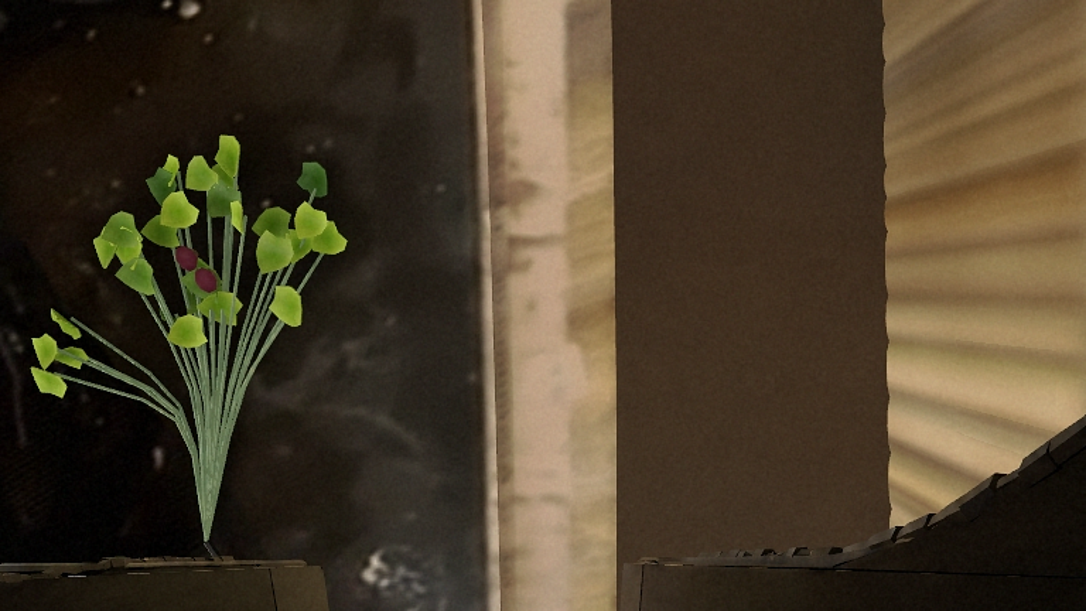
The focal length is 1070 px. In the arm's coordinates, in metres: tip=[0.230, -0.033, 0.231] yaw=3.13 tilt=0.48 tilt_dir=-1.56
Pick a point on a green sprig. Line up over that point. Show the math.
Green sprig: at (118, 228)
Going straight down, the gripper lands at: (522, 385)
Error right in the image ≈ -0.090 m
Error up in the image ≈ 0.036 m
Image right, in the arm's axes = (cos(yaw), sin(yaw)) = (cos(3.13), sin(3.13)) = (-1.000, 0.012)
Image up, in the arm's axes = (-sin(yaw), cos(yaw)) = (-0.012, -1.000)
Move = error right × image right + error up × image up = -0.090 × (-1.000, 0.012) + 0.036 × (-0.012, -1.000) = (0.090, -0.037) m
Target = tip + move = (0.230, -0.033) + (0.090, -0.037) = (0.320, -0.070) m
Length of the move = √(0.090² + (-0.037)²) = 0.097 m
Lined up before moving (within 0.02 m)? 0.097 ≥ 0.02, so no
